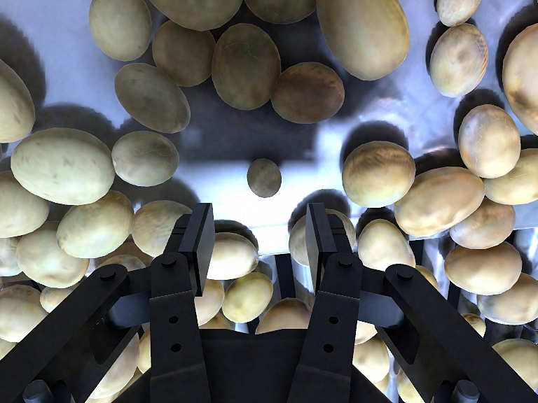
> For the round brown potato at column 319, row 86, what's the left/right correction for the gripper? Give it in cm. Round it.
3 cm right
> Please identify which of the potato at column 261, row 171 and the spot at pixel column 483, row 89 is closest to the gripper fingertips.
the potato at column 261, row 171
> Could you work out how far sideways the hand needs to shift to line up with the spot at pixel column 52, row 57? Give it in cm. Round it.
11 cm left
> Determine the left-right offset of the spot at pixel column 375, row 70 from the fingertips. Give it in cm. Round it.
5 cm right
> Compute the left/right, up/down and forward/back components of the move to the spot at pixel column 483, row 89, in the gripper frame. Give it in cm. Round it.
12 cm right; 4 cm up; 6 cm forward
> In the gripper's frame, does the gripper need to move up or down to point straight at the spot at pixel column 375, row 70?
up
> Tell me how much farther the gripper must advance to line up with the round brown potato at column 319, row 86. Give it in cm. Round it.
4 cm
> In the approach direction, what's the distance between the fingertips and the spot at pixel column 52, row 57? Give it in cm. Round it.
6 cm
